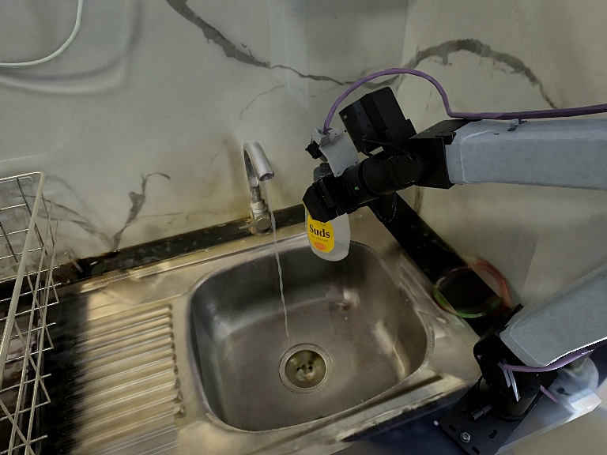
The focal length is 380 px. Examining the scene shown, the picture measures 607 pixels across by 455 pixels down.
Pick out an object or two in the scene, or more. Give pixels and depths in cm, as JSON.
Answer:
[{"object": "dish rack", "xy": [26, 426], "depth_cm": 54.0}, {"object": "white hose", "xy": [40, 61], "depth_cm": 55.6}, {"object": "silver faucet spout", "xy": [257, 158], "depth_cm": 62.9}]

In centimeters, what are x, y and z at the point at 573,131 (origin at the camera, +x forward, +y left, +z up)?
(31.1, -22.1, 7.9)

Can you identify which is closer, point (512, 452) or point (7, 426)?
point (7, 426)

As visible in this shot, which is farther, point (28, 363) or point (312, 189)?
point (28, 363)

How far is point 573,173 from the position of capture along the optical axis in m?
0.32

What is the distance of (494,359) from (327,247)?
1.028 ft

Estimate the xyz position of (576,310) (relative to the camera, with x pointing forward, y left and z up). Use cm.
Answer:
(36.9, -26.6, -8.0)

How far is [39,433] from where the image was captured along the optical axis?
514mm

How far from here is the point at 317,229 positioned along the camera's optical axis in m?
0.66

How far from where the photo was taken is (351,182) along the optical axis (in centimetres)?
53.5

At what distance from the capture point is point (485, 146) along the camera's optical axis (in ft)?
1.20

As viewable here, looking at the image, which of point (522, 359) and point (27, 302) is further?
point (27, 302)

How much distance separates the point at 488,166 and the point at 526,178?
3.6cm

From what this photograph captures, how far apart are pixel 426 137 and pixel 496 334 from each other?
0.25 meters

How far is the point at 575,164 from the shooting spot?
0.31 m

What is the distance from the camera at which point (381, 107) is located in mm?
454

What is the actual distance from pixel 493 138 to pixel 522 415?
389 millimetres

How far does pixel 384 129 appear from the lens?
0.46m
